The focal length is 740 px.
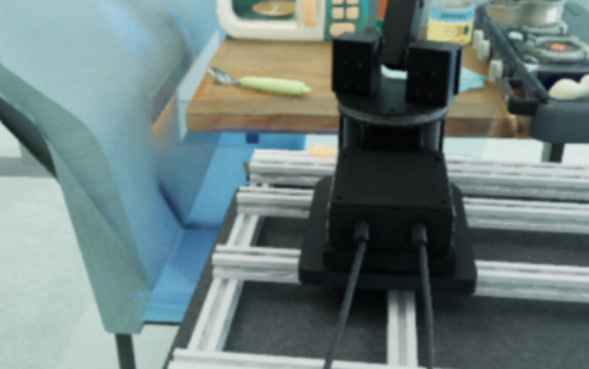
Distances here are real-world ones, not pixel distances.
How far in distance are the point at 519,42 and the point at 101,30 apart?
55.7 centimetres

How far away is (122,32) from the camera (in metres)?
1.039

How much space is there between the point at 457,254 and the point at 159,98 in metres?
0.581

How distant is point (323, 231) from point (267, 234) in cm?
10.6

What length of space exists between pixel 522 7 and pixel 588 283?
0.426 meters

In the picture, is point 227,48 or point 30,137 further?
point 227,48

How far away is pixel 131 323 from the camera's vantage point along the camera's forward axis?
0.921m

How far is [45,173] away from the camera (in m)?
2.259

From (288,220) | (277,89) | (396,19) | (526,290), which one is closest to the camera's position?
(526,290)

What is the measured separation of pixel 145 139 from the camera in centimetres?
94.0

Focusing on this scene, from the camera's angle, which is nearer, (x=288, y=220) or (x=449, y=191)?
(x=449, y=191)

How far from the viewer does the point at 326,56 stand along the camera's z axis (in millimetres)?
1064

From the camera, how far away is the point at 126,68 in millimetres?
961

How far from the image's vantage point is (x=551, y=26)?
3.329ft

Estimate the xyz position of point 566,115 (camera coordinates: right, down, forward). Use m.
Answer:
(0.284, -0.072, 0.771)

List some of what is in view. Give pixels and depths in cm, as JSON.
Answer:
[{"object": "spoon", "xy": [255, 82], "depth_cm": 93.0}, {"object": "silver container", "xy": [539, 6], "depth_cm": 86.4}]

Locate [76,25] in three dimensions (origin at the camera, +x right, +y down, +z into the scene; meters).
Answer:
(-0.287, -0.209, 0.970)

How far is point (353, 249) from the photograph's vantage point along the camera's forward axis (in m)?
0.540
